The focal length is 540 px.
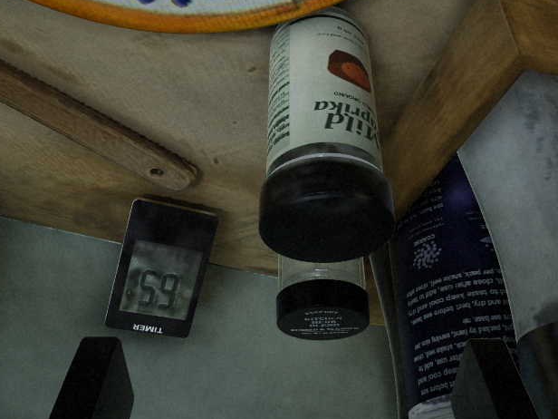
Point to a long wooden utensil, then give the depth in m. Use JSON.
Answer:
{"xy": [48, 100], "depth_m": 0.280}

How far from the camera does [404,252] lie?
295 mm

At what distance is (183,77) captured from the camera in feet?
0.911

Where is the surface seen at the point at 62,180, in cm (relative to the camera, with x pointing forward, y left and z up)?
(35.3, 14.2, 1.9)

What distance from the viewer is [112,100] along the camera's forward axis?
11.49 inches

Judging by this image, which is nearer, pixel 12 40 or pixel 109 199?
pixel 12 40

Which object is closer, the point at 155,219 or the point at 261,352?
the point at 155,219

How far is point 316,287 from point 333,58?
0.109 metres

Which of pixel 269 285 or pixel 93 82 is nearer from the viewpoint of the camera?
pixel 93 82

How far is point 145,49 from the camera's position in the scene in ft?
0.862

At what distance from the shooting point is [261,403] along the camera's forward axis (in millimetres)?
413

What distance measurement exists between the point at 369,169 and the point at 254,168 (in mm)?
158

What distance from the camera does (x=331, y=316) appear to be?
268mm

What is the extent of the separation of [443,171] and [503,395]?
0.218 metres

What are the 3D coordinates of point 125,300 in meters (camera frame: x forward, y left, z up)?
(0.357, 0.102, -0.061)

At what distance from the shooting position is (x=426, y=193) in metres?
0.297

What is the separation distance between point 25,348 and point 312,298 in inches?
8.57

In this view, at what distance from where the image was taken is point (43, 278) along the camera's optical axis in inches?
15.33
